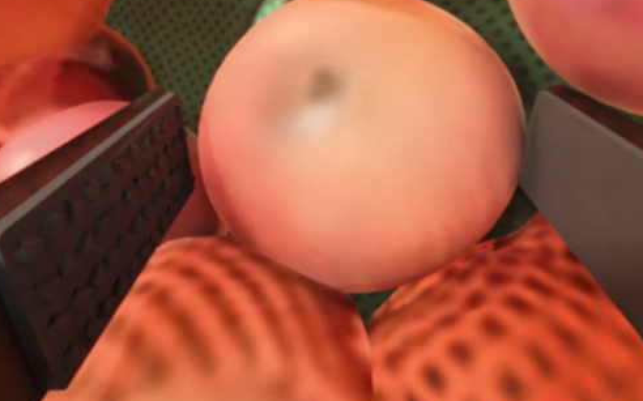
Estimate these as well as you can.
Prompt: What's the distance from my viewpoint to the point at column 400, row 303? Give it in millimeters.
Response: 99 mm

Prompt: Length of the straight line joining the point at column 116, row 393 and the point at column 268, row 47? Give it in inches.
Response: 2.7 in

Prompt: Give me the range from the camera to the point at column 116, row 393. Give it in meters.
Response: 0.070 m

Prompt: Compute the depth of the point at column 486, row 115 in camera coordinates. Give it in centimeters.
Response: 7.7 cm

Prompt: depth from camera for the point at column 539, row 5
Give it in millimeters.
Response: 66 mm

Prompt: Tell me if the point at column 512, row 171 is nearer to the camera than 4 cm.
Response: no

